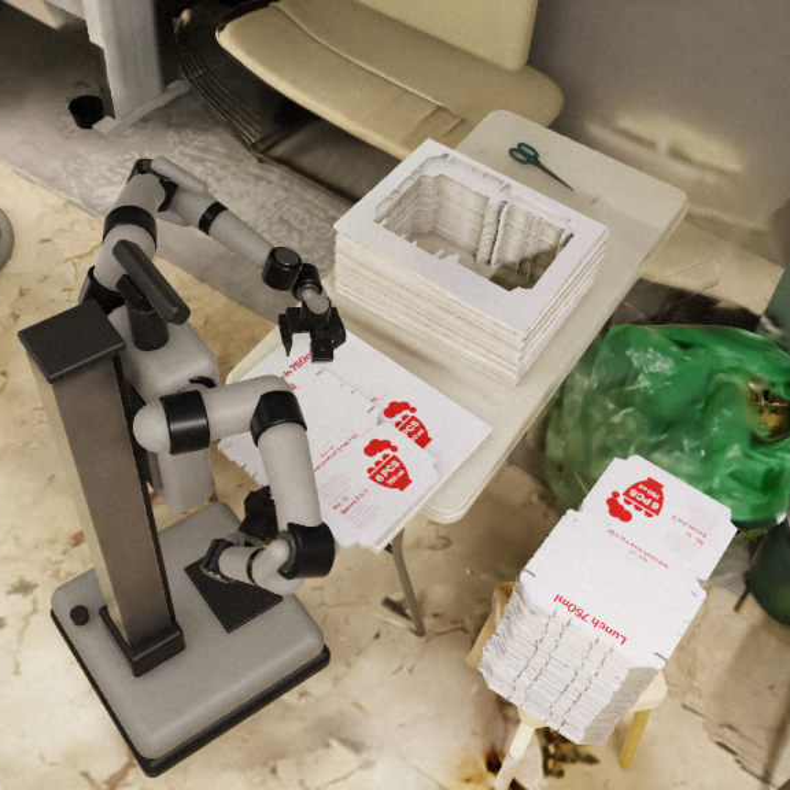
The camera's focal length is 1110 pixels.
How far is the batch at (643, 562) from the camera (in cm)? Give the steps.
Real size ≈ 28.4 cm
Edges: (566, 513), (702, 600)
Size in the image = √((702 - 566)² + (600 - 513)²) = 161 px
Depth = focal length × real size / size in the image = 1110 × 28.4 / 161 = 195.8 cm
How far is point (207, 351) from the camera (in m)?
1.781
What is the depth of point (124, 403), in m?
1.791
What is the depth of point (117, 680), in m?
2.413
